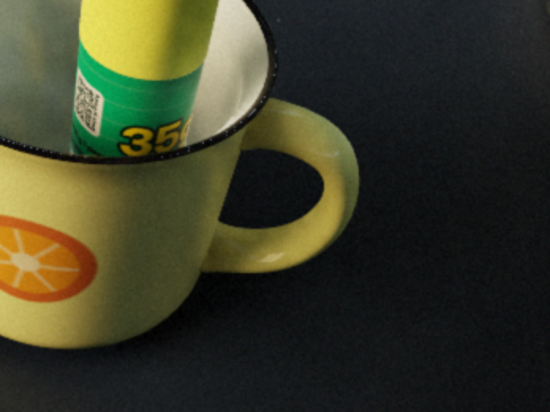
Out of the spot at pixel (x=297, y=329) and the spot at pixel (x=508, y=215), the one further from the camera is the spot at pixel (x=508, y=215).
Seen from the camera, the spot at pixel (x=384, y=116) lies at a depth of 14.1 inches.
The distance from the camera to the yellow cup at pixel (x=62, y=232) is 7.9 inches.
